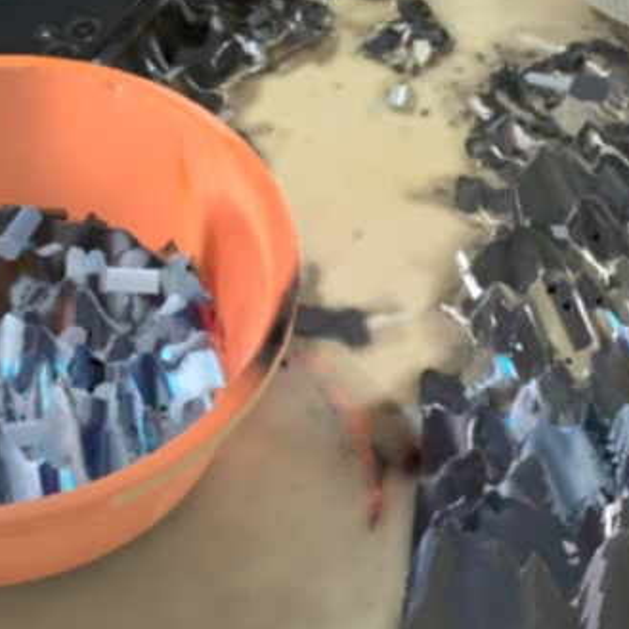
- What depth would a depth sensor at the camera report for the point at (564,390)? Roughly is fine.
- ~217 cm
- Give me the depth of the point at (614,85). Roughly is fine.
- ~231 cm
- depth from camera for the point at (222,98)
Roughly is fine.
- ~232 cm
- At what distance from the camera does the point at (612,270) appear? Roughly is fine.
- ~222 cm
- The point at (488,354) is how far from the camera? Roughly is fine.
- ~218 cm
